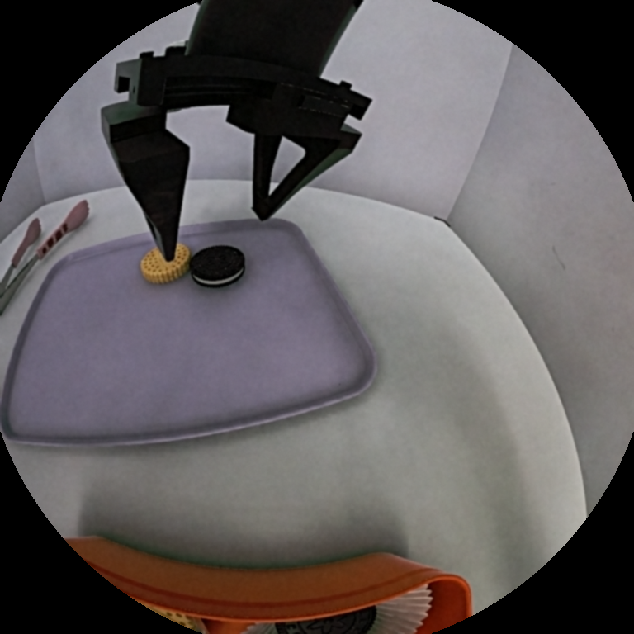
d(the spot at pixel column 553, row 263, the purple tray located at column 165, row 355) ... 48.9 cm
relative depth the spot at pixel column 447, row 365 wrt the purple tray located at column 165, row 355 ... 4.4 cm
farther item, the spot at pixel column 250, row 93 vs the spot at pixel column 100, row 458 ... the spot at pixel column 100, row 458
